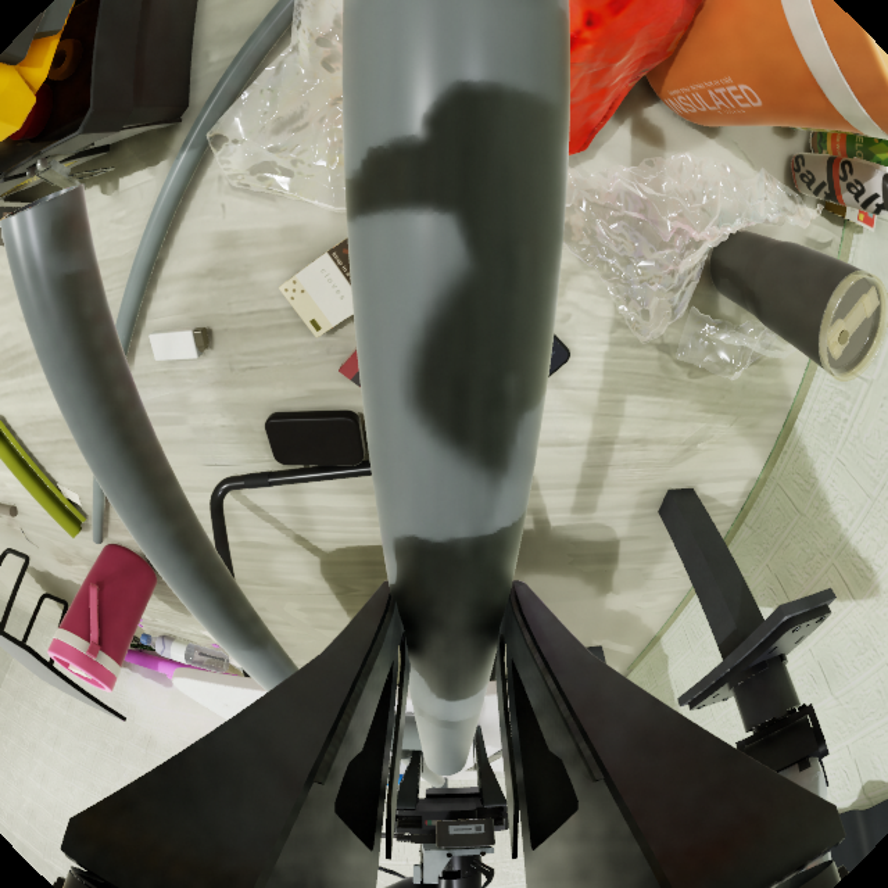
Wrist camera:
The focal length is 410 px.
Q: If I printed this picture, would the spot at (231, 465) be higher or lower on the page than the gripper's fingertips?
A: higher
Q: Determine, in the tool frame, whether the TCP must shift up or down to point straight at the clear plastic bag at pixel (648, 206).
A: up
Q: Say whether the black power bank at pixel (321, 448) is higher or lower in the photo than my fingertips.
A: higher
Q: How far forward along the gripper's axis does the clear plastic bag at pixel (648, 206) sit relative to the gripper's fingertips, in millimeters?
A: 210 mm
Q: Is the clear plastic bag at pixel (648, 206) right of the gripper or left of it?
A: right
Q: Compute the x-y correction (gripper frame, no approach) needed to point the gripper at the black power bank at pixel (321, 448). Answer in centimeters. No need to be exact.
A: left: 13 cm and down: 10 cm
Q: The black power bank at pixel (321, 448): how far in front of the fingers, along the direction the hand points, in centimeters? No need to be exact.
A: 31 cm
